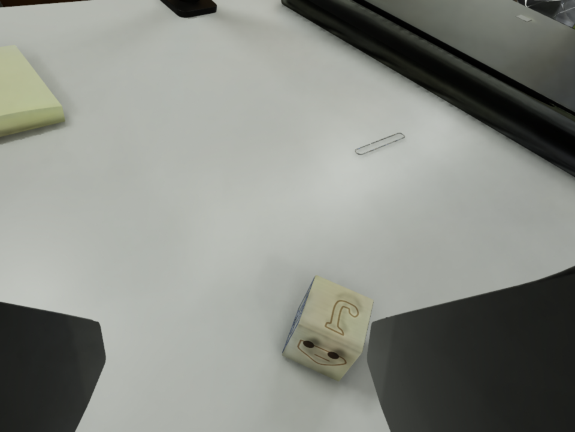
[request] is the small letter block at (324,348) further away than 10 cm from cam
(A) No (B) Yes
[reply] (B)
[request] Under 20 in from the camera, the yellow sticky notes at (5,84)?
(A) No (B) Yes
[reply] (B)
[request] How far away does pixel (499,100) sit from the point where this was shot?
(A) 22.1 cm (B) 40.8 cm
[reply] (B)
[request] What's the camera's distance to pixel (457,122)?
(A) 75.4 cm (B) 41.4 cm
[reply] (B)
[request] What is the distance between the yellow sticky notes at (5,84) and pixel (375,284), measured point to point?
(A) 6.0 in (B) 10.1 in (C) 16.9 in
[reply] (B)
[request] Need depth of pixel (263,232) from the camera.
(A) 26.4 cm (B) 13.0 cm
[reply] (A)
